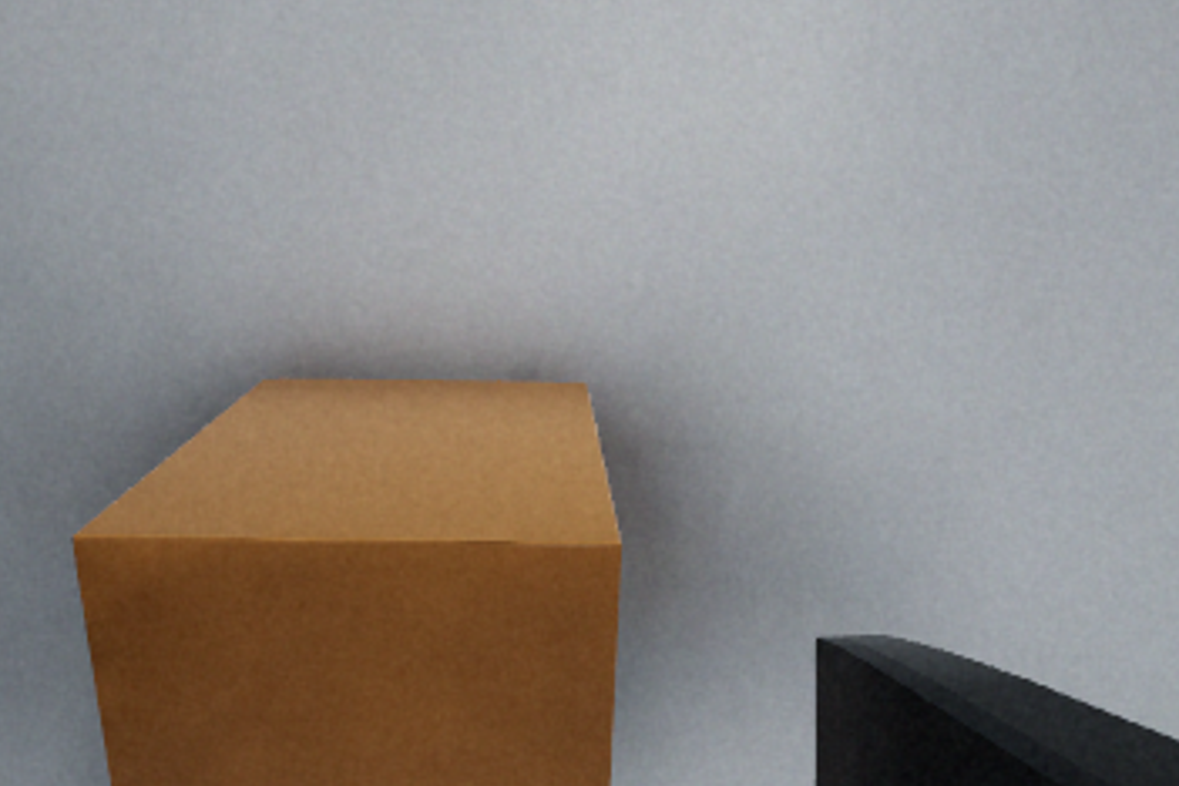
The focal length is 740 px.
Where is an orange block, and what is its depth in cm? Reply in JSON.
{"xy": [267, 740], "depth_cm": 5.8}
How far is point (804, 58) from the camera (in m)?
0.08
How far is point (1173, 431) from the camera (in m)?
0.09
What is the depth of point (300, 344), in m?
0.09
